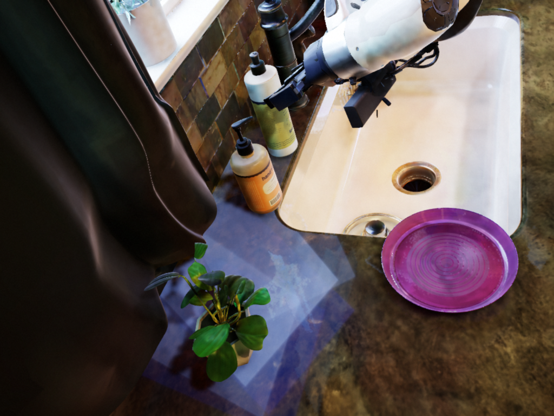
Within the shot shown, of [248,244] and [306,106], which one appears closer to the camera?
[248,244]

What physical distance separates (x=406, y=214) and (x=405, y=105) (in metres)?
0.390

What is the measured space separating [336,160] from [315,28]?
1.307 feet

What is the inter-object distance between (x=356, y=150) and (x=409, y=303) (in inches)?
24.94

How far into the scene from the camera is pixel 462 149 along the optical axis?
3.812 feet

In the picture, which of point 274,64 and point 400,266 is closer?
point 400,266

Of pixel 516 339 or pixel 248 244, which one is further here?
pixel 248 244

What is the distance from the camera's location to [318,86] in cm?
110.6

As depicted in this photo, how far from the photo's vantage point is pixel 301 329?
0.695 metres

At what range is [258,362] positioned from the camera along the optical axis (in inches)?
26.64

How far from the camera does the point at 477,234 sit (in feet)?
2.369

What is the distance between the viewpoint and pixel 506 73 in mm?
1100

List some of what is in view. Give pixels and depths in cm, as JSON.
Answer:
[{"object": "sink drain", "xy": [411, 183], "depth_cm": 120.3}, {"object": "faucet spout", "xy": [304, 24], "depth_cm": 95.7}, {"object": "orange hand soap bottle", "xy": [251, 183], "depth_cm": 80.6}, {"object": "green plant", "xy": [232, 328], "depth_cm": 62.4}, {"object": "purple plate", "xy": [442, 268], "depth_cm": 69.6}]

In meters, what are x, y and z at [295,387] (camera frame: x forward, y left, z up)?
(0.639, -0.024, -0.240)

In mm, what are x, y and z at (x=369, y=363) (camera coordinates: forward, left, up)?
(635, -123, -207)

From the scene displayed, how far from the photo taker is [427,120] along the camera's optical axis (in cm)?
125.8

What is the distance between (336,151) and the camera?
116.3 cm

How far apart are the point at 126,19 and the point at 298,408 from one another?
1.982ft
